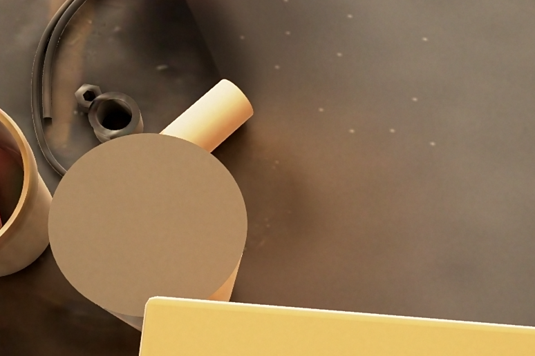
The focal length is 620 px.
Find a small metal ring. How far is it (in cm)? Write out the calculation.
Pixel: (130, 106)
Edge pixels: (89, 121), (138, 109)
Size in pixels = √((138 − 89)² + (121 − 109)²) = 50 px
Physical size ≈ 3.7 cm
Depth = focal length × physical size / size in pixels = 620 × 3.7 / 50 = 45.9 cm
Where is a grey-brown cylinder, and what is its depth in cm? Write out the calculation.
Pixel: (139, 219)
Edge pixels: (55, 259), (242, 196)
Size in pixels = √((242 − 55)² + (259 − 196)²) = 197 px
Physical size ≈ 9.2 cm
Depth = focal length × physical size / size in pixels = 620 × 9.2 / 197 = 29.0 cm
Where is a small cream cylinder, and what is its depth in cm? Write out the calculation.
Pixel: (226, 99)
Edge pixels: (193, 104), (224, 139)
Size in pixels = √((224 − 193)² + (139 − 104)²) = 47 px
Physical size ≈ 3.6 cm
Depth = focal length × physical size / size in pixels = 620 × 3.6 / 47 = 47.5 cm
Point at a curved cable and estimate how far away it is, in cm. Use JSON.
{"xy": [72, 7], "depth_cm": 49.6}
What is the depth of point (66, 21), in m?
0.495
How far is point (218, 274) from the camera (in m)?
0.297
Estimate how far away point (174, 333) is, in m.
0.185
